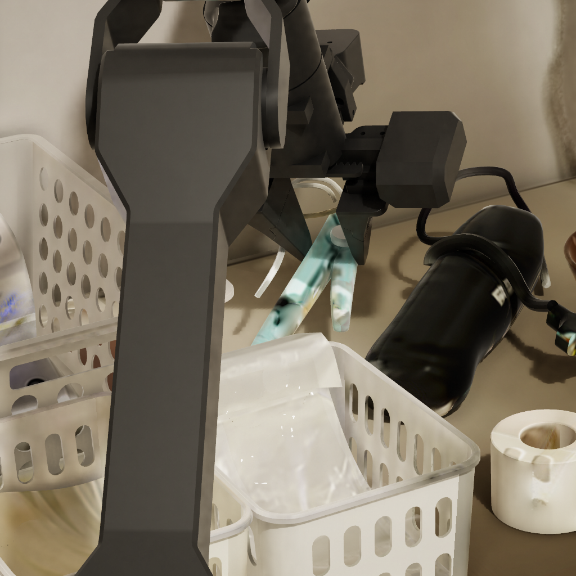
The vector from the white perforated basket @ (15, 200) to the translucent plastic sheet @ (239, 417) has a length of 0.297 meters.
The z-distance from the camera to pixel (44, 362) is 1.214 meters.
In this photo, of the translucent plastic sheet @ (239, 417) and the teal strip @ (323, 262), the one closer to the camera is the translucent plastic sheet.
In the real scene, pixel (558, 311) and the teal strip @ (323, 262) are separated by 0.147 meters, point to point.
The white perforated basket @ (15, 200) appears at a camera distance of 1.365 meters.
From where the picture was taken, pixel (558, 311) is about 1.269 meters away.
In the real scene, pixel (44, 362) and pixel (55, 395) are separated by 0.101 meters, point to point.
